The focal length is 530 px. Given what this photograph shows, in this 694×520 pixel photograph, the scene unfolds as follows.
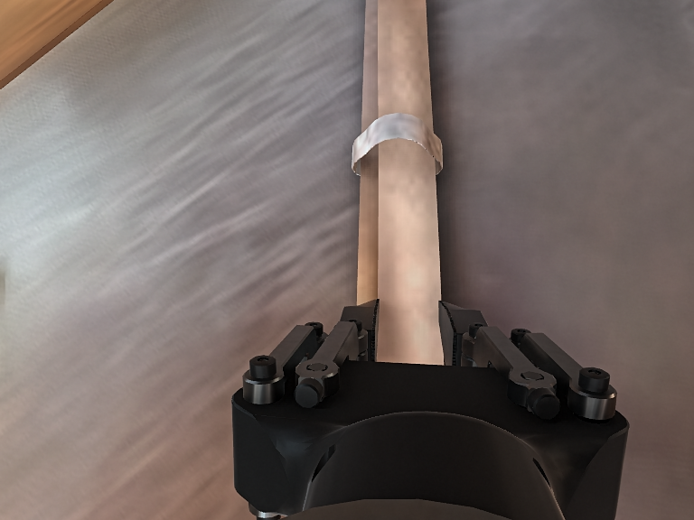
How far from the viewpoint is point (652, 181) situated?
26.3 centimetres

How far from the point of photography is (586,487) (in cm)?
11.1

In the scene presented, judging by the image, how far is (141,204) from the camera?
279 mm

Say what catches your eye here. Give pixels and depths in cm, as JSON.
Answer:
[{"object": "silvery-white curved band", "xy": [386, 126], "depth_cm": 23.6}]

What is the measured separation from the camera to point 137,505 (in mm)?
236

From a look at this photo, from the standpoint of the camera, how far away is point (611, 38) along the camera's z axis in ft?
0.947

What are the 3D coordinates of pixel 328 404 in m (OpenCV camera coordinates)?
(-0.004, 0.034, 0.124)

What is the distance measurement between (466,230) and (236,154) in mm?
128

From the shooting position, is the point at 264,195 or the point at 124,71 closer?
the point at 264,195

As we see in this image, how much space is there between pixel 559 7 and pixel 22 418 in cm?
35.4

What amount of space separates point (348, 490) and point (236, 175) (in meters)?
0.222

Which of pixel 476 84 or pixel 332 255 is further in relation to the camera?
pixel 476 84

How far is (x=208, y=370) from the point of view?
25.1 cm

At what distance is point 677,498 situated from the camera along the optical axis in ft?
0.732

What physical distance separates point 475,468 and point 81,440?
8.85 inches

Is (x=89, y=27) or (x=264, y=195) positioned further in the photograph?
(x=89, y=27)

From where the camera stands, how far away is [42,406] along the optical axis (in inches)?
9.91

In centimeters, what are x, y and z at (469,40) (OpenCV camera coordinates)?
(6.9, -12.3, 29.5)
